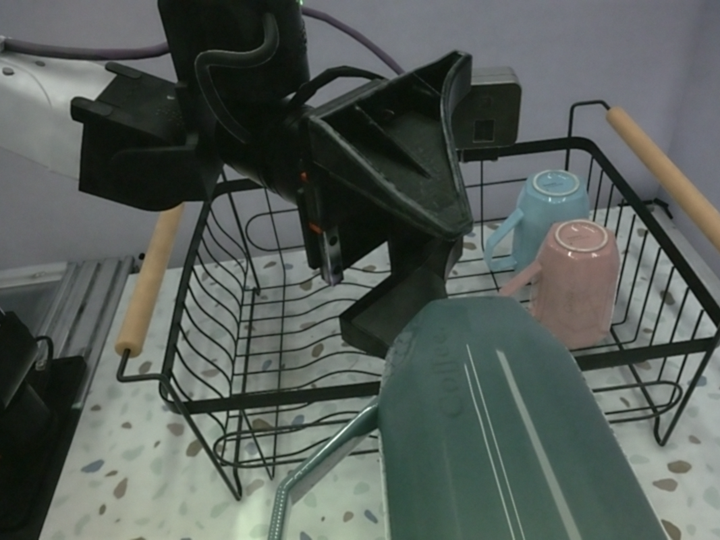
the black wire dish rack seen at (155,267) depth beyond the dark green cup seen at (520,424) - 310 mm
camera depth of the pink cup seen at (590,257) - 520 mm
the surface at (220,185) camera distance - 653 mm
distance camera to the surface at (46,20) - 630 mm
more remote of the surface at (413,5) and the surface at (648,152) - The surface at (413,5)
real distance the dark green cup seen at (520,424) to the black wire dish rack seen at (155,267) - 377 mm
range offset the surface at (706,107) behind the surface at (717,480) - 182 mm
